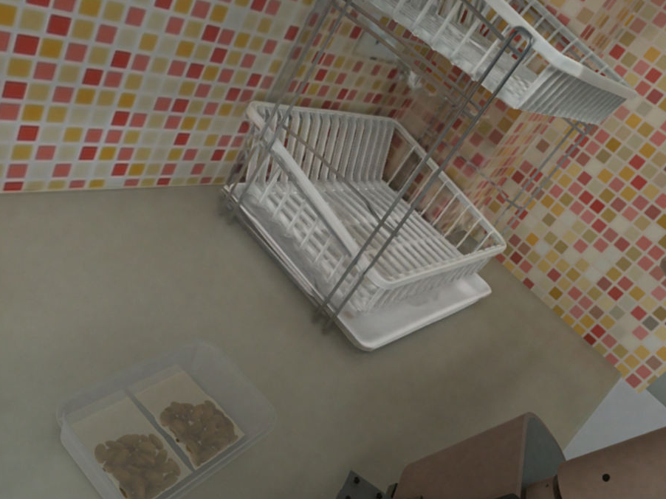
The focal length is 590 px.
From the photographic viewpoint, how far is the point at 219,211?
827 millimetres

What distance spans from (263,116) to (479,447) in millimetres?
564

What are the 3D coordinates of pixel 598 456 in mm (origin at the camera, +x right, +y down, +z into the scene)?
(129, 101, 288)

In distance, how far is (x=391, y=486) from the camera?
1.316 feet

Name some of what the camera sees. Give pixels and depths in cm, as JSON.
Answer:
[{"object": "white dish drying rack", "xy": [486, 65], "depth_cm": 67.4}]

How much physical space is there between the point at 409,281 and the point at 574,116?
30.5 centimetres

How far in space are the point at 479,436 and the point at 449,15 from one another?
0.430 metres

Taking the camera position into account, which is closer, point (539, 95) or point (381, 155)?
point (539, 95)

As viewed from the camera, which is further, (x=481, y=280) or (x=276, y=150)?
(x=481, y=280)

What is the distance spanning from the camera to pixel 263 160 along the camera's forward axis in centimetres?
76.9

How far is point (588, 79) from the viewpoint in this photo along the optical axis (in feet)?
2.062

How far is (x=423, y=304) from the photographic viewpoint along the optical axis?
88.4 centimetres

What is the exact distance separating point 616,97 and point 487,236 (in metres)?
0.296

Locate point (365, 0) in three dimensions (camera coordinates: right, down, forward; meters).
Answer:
(0.036, -0.283, 0.664)

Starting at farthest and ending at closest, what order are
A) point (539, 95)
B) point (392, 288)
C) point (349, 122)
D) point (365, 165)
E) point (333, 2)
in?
point (365, 165), point (349, 122), point (392, 288), point (333, 2), point (539, 95)

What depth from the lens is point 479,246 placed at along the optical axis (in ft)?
3.272

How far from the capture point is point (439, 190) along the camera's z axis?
1.033m

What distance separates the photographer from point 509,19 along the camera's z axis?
55.7 cm
